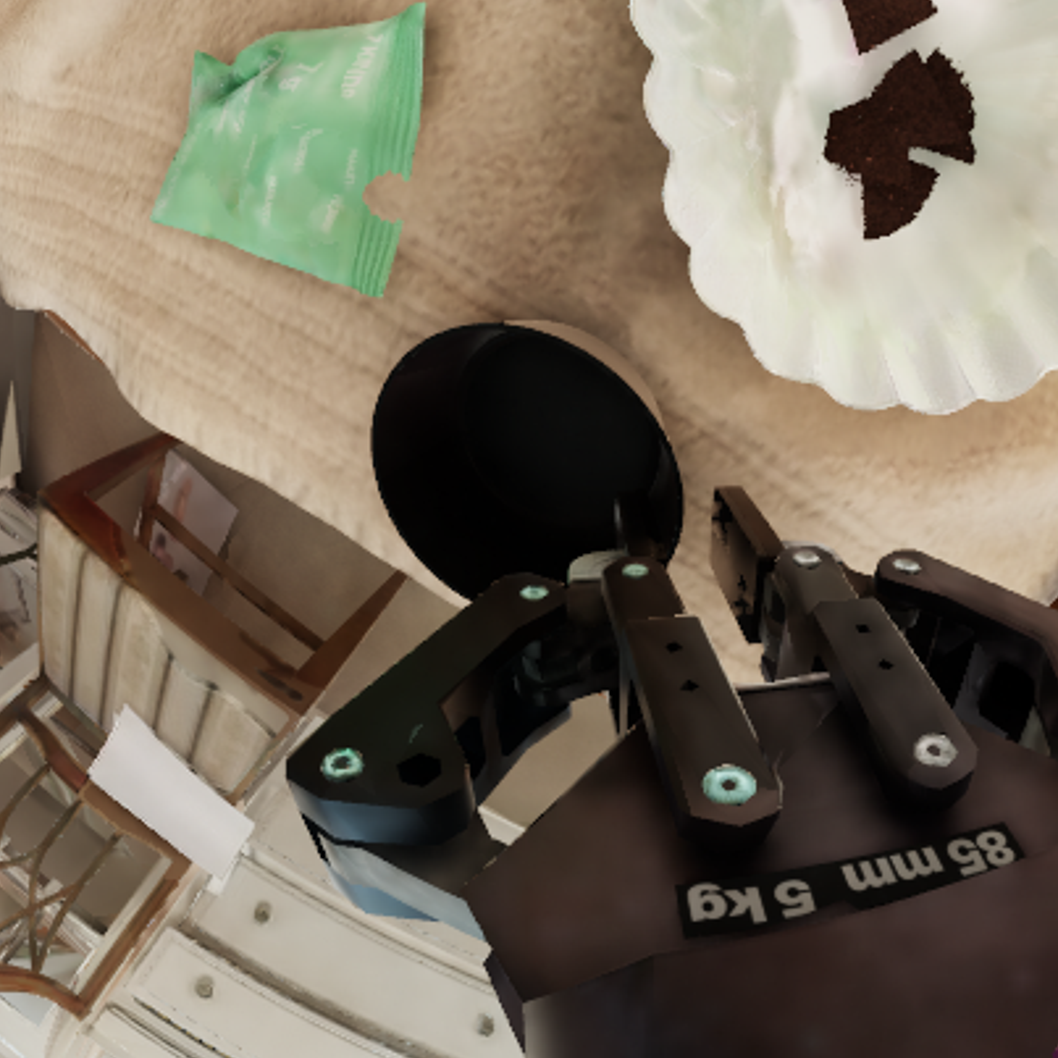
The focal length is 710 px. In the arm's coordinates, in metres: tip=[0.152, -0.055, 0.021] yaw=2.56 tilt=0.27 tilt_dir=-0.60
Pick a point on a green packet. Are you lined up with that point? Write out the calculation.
Green packet: pixel (295, 190)
Going straight down, the gripper lands at: (676, 521)
Error right in the image ~ -0.115 m
Error up in the image ~ 0.087 m
Image right, in the arm's axes = (cos(yaw), sin(yaw)) = (cos(2.56), sin(2.56)) = (-0.836, 0.549)
Image up, in the arm's axes = (-sin(yaw), cos(yaw)) = (-0.549, -0.836)
Move = error right * image right + error up * image up = -0.115 * (-0.836, 0.549) + 0.087 * (-0.549, -0.836) = (0.048, -0.136) m
Target = tip + move = (0.152, -0.055) + (0.048, -0.136) = (0.200, -0.191) m
Distance to move = sqrt(0.048**2 + (-0.136)**2) = 0.144 m
Lined up (within 0.02 m)? 0.144 >= 0.02, so no
